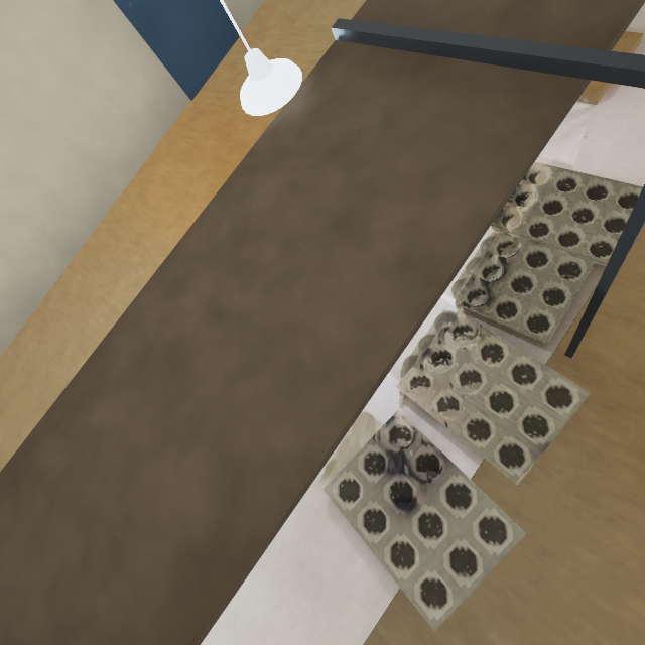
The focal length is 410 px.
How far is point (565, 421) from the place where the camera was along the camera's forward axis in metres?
1.435

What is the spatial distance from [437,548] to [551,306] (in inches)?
39.14

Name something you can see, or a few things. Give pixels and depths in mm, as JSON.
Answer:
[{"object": "trays", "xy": [463, 541], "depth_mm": 1422}]

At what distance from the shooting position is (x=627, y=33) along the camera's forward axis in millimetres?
1909

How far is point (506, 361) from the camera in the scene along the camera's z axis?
158.2cm

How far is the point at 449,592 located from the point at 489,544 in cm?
20.7

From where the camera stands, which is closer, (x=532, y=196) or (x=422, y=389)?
(x=422, y=389)

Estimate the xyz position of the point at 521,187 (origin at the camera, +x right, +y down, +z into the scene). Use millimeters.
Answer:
(881, -596, 1816)

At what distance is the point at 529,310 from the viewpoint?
5.292ft

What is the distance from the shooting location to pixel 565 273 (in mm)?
1636

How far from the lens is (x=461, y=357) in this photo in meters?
1.647

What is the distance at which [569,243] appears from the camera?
5.487ft

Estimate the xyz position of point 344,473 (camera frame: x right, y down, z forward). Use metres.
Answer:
(0.087, 0.608, 1.656)

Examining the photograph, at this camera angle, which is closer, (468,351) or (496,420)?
(496,420)

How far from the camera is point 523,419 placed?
150.6cm

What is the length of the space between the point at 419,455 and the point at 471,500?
0.233 m

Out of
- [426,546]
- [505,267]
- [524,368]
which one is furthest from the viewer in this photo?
[505,267]

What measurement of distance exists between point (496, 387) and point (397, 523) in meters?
0.630
